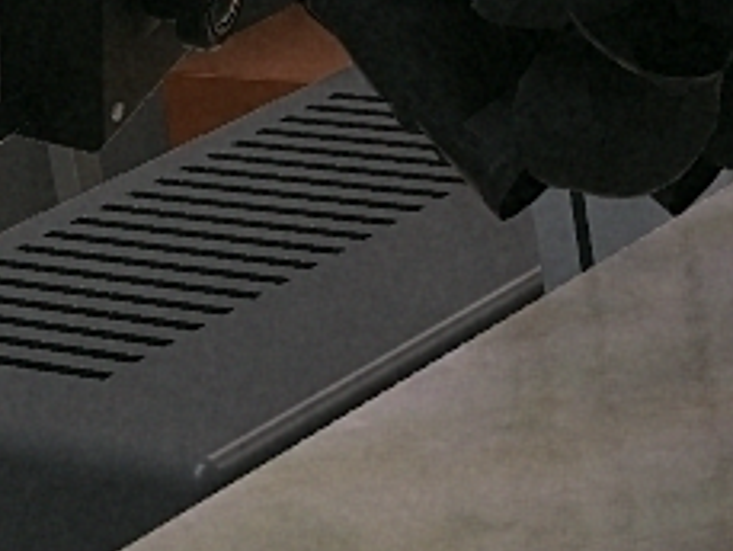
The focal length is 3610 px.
**Question:** Pixel [129, 104] or pixel [36, 536], which one's closer?
**Answer:** Pixel [129, 104]

**Question:** Judging by depth only, is pixel [526, 533] nearer to the viewer than pixel [673, 24]? Reply YES or NO.
**Answer:** NO

**Question:** What depth would a depth sensor at the camera report for pixel [392, 411]? [mm]
**Answer:** Approx. 943 millimetres

**Question:** What's the range from the camera to pixel [430, 27]? [mm]
**Answer:** Approx. 476 millimetres

**Question:** For this image, determine the depth of pixel [312, 193]. [mm]
**Answer:** Approx. 1432 millimetres

**Question:** what's the real distance pixel [526, 533] to pixel [129, 104]
[mm]
**Answer:** Approx. 344 millimetres

**Question:** I'd like to know the distance between pixel [312, 193] and pixel [430, 27]. [mm]
**Answer:** Approx. 956 millimetres

